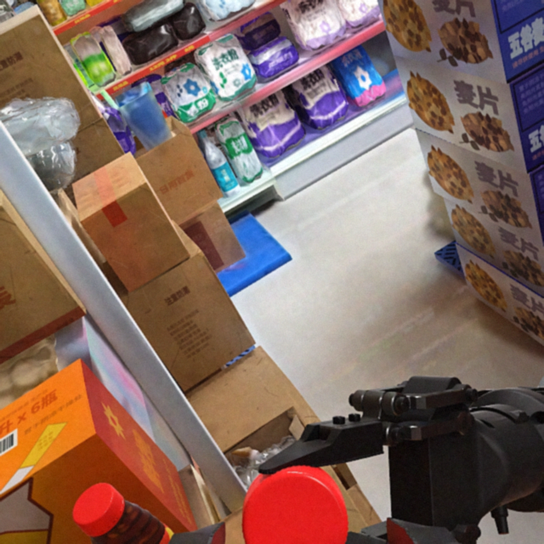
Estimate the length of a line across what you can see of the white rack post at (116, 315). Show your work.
Physical span ≈ 4.3 cm
Edge pixels: (99, 327), (126, 309)
Span in the image = √((126 - 99)² + (327 - 309)²) = 32 px
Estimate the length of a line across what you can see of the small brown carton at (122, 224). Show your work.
Physical span ≈ 18.7 cm
Edge pixels: (94, 242), (160, 202)
Span in the image = √((160 - 94)² + (242 - 202)²) = 77 px
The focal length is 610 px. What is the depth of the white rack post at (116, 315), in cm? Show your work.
Depth = focal length × physical span / span in the image = 610 × 4.3 / 32 = 82.0 cm
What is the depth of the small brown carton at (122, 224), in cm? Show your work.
Depth = focal length × physical span / span in the image = 610 × 18.7 / 77 = 148.1 cm
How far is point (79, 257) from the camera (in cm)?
77.3
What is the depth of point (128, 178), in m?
1.543
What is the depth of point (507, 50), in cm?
114.8
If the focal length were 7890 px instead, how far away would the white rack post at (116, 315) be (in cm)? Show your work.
Depth = focal length × physical span / span in the image = 7890 × 4.3 / 32 = 1060.2 cm
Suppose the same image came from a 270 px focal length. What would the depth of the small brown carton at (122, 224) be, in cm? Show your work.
Depth = focal length × physical span / span in the image = 270 × 18.7 / 77 = 65.6 cm
